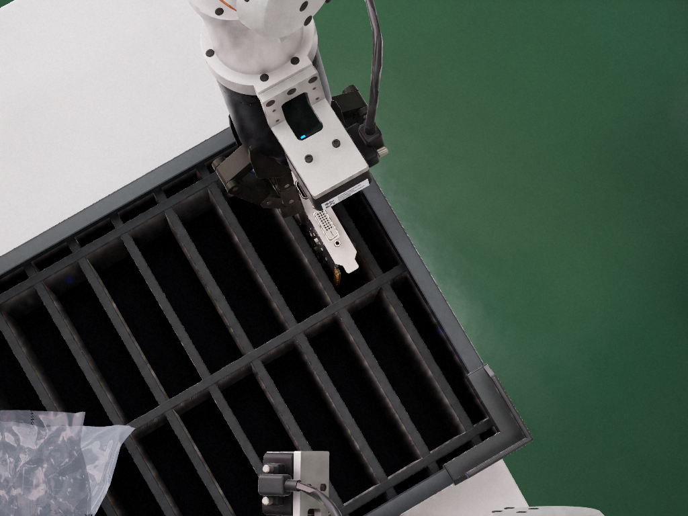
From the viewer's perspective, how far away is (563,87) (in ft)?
8.49

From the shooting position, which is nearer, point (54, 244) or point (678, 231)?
point (54, 244)

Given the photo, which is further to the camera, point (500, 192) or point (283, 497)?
point (500, 192)

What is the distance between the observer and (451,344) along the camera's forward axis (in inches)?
65.39

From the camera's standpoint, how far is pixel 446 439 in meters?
1.79

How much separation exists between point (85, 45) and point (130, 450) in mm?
369

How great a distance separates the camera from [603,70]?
259.1 cm

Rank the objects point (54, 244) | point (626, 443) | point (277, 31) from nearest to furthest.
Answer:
point (277, 31) → point (54, 244) → point (626, 443)

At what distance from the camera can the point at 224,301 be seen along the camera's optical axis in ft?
5.52

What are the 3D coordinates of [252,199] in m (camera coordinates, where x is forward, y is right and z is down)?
(1.530, -0.064, -0.041)

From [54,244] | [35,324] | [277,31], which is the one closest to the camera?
[277,31]

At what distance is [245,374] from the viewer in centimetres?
177.2

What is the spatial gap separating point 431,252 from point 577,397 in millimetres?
241

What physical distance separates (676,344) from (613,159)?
9.09 inches

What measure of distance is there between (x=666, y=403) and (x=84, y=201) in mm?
968

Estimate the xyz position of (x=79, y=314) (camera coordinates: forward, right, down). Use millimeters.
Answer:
(1797, -219, 47)

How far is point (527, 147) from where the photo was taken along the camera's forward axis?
257.9cm

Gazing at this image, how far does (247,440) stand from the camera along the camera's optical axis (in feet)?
5.48

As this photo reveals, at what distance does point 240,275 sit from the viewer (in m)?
1.81

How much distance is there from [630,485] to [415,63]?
55.8 cm

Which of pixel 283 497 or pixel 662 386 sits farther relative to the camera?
pixel 662 386

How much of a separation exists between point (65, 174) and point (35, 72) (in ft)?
0.30

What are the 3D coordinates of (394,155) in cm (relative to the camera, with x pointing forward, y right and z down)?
(257.4, 5.9, -12.1)
